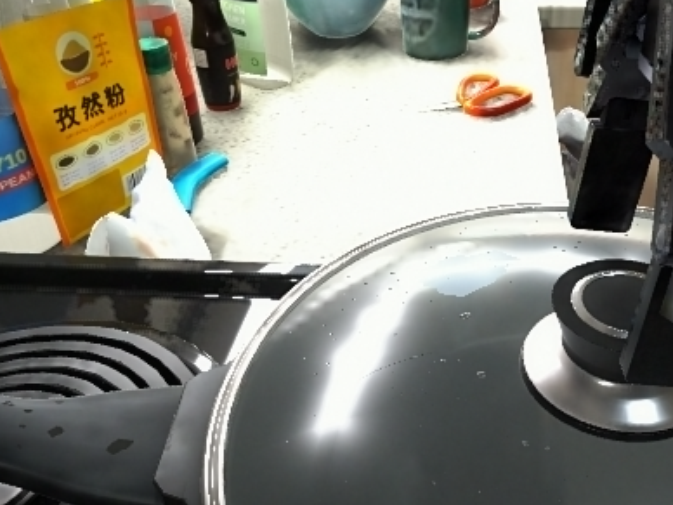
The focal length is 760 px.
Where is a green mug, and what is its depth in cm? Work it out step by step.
Location: (432, 39)
Edges: (400, 6), (500, 6)
Apparent size = 500 - 400 = 100 px
Actual size ~ 12.0 cm
Depth = focal length * actual size / apparent size = 760 * 12.0 / 100 = 91.2 cm
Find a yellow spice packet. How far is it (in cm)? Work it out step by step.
Location: (80, 143)
Edges: (58, 12), (128, 206)
Apparent size = sqrt((128 - 58)**2 + (206 - 12)**2) = 206 px
Actual size ~ 16.1 cm
Depth = focal length * actual size / apparent size = 760 * 16.1 / 206 = 59.4 cm
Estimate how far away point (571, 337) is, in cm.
22.1
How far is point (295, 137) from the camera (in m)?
0.747
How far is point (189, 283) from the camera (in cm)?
44.4
